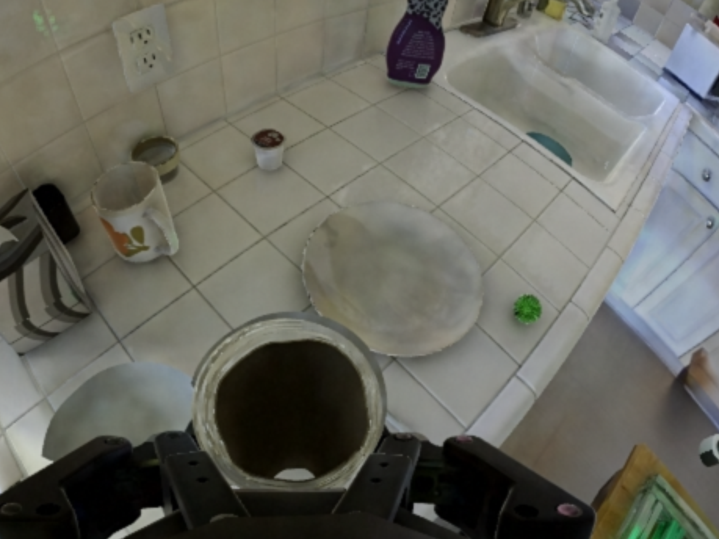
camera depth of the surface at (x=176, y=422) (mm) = 185
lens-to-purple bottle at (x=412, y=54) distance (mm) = 744
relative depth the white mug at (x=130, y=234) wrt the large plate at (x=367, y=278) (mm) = -76
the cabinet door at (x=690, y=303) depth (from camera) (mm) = 1459
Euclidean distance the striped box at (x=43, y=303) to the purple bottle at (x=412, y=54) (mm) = 698
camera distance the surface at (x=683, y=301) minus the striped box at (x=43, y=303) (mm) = 1090
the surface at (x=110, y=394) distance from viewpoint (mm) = 138
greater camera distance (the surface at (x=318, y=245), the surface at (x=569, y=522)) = surface at (x=318, y=245)
